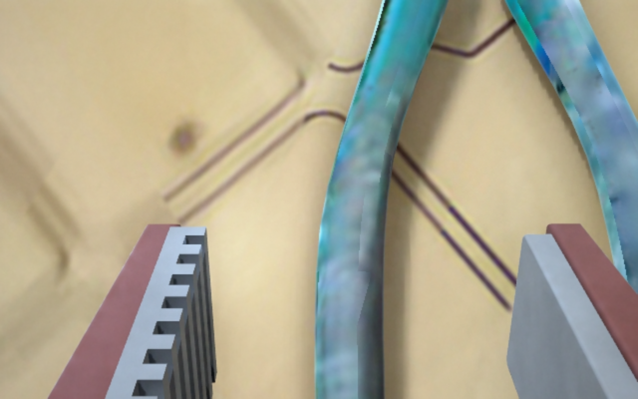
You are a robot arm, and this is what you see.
The teal handled pliers @ [347, 261] lie at roughly 0.128 m from the camera.
The actual distance between the teal handled pliers @ [347, 261] and the spot at pixel [346, 363] is close to 0.017 m.
Measured point to point, the spot at pixel [592, 221] and the spot at pixel [436, 271] are 0.031 m apart.
Looking through the camera, the spot at pixel [31, 276] is about 0.140 m away.
The depth of the spot at pixel [623, 237] is 0.132 m.
As far as I can tell, the spot at pixel [436, 271] is 0.140 m from the camera.
As far as I can tell, the spot at pixel [346, 363] is 0.124 m from the camera.
